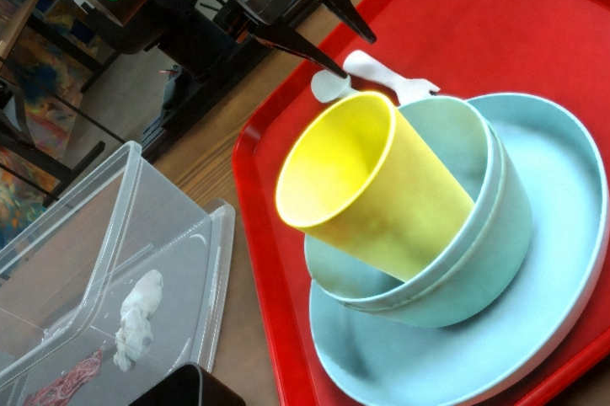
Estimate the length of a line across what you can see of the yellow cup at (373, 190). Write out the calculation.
Actual size ≈ 6.6 cm
Edges: (323, 241), (423, 141)
Apparent size = √((423 - 323)² + (241 - 141)²) = 141 px
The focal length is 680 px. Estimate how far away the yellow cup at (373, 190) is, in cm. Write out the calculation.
Depth = focal length · actual size / apparent size = 680 · 6.6 / 141 = 31.8 cm
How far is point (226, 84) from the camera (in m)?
0.783
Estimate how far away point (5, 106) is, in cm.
47.3
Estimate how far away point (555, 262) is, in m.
0.320
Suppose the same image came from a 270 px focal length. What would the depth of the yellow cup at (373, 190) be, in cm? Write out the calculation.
Depth = focal length · actual size / apparent size = 270 · 6.6 / 141 = 12.6 cm
